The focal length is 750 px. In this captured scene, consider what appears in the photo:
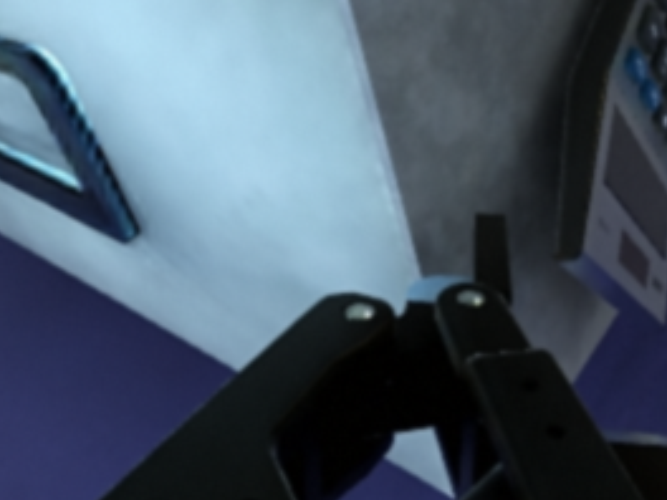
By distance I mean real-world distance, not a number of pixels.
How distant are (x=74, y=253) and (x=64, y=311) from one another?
0.088 m

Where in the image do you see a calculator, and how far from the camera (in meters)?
(622, 215), 0.201 meters

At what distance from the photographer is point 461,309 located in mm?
121

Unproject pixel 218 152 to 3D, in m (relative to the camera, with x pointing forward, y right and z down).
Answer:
(0.205, -0.030, -0.026)

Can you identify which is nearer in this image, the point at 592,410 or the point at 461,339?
the point at 461,339

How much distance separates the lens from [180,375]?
1.280 feet

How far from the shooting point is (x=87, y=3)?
19.9cm

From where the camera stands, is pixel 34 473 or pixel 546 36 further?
pixel 34 473

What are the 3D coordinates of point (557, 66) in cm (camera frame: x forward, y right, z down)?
(19.1, 6.0, -4.9)

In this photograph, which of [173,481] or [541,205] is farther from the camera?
[541,205]

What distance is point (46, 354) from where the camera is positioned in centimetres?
42.9

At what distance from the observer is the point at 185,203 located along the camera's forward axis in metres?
0.243

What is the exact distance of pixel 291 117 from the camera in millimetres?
168

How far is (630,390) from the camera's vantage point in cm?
30.6

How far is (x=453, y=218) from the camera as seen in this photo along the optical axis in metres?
0.176

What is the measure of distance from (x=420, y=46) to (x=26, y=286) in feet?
1.275

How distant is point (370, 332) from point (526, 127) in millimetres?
96

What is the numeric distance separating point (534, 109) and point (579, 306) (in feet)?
0.309
